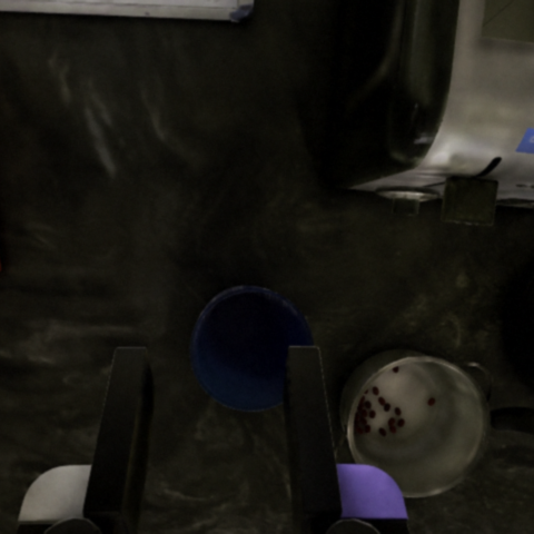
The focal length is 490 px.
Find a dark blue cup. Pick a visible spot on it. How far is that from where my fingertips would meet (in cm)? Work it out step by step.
Where the fingertips would meet: pixel (218, 368), depth ≈ 12.1 cm
Dark blue cup: pixel (248, 371), depth ≈ 40.8 cm
Ahead = object depth - fingertip depth = 40.8 - 12.1 = 28.7 cm
Right of the fingertips ≈ 1.8 cm
Down from the fingertips ≈ 6.1 cm
Straight-line distance = √(ahead² + right² + down²) = √(28.7² + 1.8² + 6.1²) = 29.4 cm
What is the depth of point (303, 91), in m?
0.442
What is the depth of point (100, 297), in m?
0.447
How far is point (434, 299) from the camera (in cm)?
46.2
